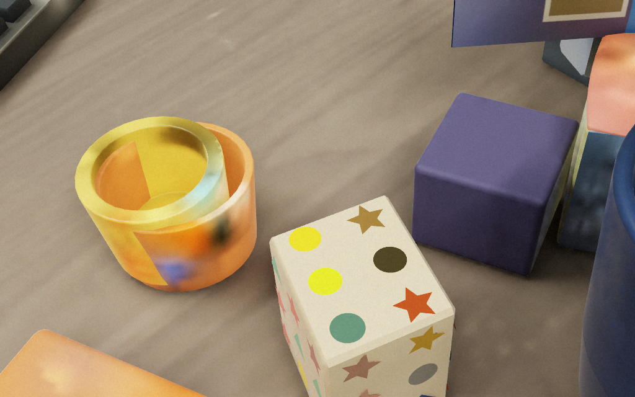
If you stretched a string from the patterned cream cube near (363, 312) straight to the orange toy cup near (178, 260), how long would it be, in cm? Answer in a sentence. Measured point to point, the patterned cream cube near (363, 312) and the orange toy cup near (178, 260) are 8.2 centimetres apart.
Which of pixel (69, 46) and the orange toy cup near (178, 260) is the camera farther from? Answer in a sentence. Depth comparison of pixel (69, 46) and the orange toy cup near (178, 260): the farther is pixel (69, 46).
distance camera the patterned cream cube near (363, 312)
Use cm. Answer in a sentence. The patterned cream cube near (363, 312) is at a depth of 20.6 centimetres.
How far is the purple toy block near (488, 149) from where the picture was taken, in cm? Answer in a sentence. The distance between the lens and the purple toy block near (488, 149) is 26.0 centimetres.
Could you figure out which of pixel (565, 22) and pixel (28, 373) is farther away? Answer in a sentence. Of pixel (565, 22) and pixel (28, 373), the one sitting further away is pixel (565, 22).
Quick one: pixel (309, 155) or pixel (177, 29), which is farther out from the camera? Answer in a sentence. Of the two, pixel (177, 29) and pixel (309, 155), the farther is pixel (177, 29).
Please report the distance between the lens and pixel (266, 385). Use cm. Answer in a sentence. Pixel (266, 385) sits 25.0 centimetres from the camera.
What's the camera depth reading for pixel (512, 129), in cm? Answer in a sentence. Looking through the camera, pixel (512, 129) is about 26.6 centimetres away.
